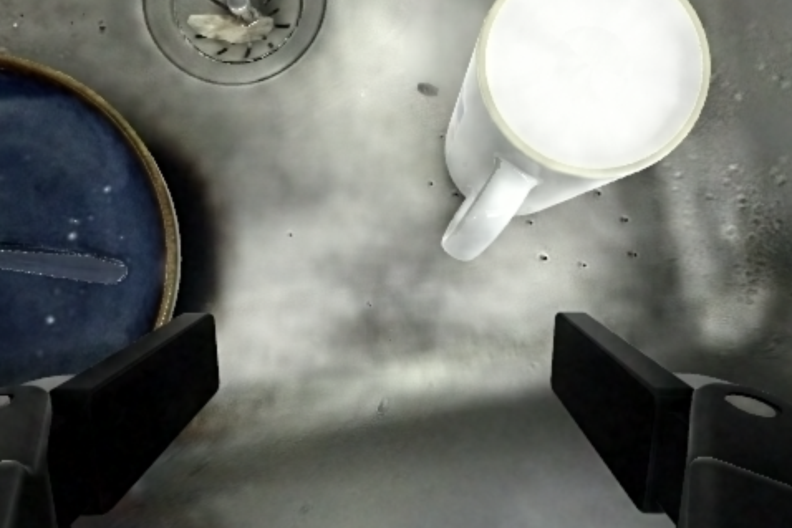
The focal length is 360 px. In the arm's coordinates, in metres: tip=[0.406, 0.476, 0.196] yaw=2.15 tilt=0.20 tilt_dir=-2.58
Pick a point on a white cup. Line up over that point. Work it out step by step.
White cup: pixel (580, 37)
Spot straight below the gripper: (393, 295)
Error right in the picture ≈ 0.067 m
Error up in the picture ≈ 0.100 m
Picture right, in the arm's axes = (cos(yaw), sin(yaw)) = (cos(2.15), sin(2.15)) = (-0.547, 0.837)
Picture up, in the arm's axes = (-sin(yaw), cos(yaw)) = (-0.837, -0.547)
Move = error right · picture right + error up · picture up = 0.067 · (-0.547, 0.837) + 0.100 · (-0.837, -0.547) = (-0.120, 0.001) m
New position = tip + move = (0.406, 0.476) + (-0.120, 0.001) = (0.286, 0.477) m
Length of the move = √((-0.120)² + 0.001²) = 0.120 m
Lined up before the move (within 0.02 m)? 0.120 ≥ 0.02, so no
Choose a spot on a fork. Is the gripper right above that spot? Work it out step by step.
Fork: pixel (82, 265)
Spot straight below the gripper: (393, 295)
Error right in the picture ≈ -0.165 m
Error up in the picture ≈ 0.017 m
Picture right, in the arm's axes = (cos(yaw), sin(yaw)) = (cos(2.15), sin(2.15)) = (-0.547, 0.837)
Picture up, in the arm's axes = (-sin(yaw), cos(yaw)) = (-0.837, -0.547)
Move = error right · picture right + error up · picture up = -0.165 · (-0.547, 0.837) + 0.017 · (-0.837, -0.547) = (0.076, -0.147) m
New position = tip + move = (0.406, 0.476) + (0.076, -0.147) = (0.482, 0.329) m
Length of the move = √(0.076² + (-0.147)²) = 0.165 m
Lined up (within 0.02 m)? 0.165 ≥ 0.02, so no
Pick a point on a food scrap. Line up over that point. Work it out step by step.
Food scrap: pixel (265, 24)
Spot straight below the gripper: (393, 295)
Error right in the picture ≈ -0.090 m
Error up in the picture ≈ 0.183 m
Picture right, in the arm's axes = (cos(yaw), sin(yaw)) = (cos(2.15), sin(2.15)) = (-0.547, 0.837)
Picture up, in the arm's axes = (-sin(yaw), cos(yaw)) = (-0.837, -0.547)
Move = error right · picture right + error up · picture up = -0.090 · (-0.547, 0.837) + 0.183 · (-0.837, -0.547) = (-0.104, -0.175) m
New position = tip + move = (0.406, 0.476) + (-0.104, -0.175) = (0.302, 0.301) m
Length of the move = √((-0.104)² + (-0.175)²) = 0.204 m
Lined up before the move (within 0.02 m)? 0.204 ≥ 0.02, so no
